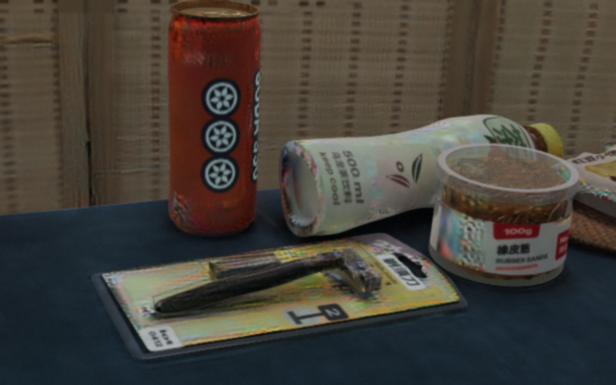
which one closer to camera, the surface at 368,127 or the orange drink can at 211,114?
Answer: The orange drink can at 211,114
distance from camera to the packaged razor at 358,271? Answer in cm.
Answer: Approx. 53 centimeters
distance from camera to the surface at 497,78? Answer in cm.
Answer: Approx. 131 centimeters
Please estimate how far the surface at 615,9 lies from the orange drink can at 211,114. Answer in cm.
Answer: Approx. 88 centimeters
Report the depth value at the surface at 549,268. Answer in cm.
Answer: Approx. 57 centimeters
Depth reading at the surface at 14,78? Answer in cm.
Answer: Approx. 118 centimeters
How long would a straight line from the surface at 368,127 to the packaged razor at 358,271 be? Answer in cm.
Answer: Approx. 78 centimeters
